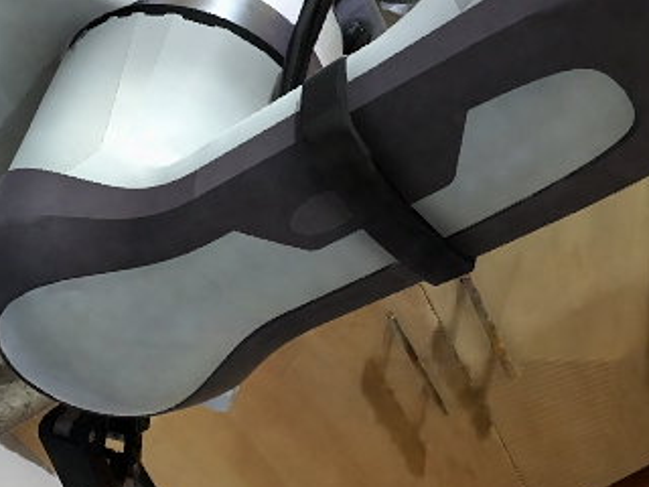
Prompt: Could you tell me how far apart the spot at pixel (416, 291) and the spot at pixel (268, 445) really are?
Response: Looks like 0.26 m.

Prompt: In this picture, how far from the camera is the spot at pixel (301, 276)?
Response: 0.32 m from the camera.

Prompt: Say the depth of the spot at pixel (461, 352).
Response: 1.41 m from the camera.

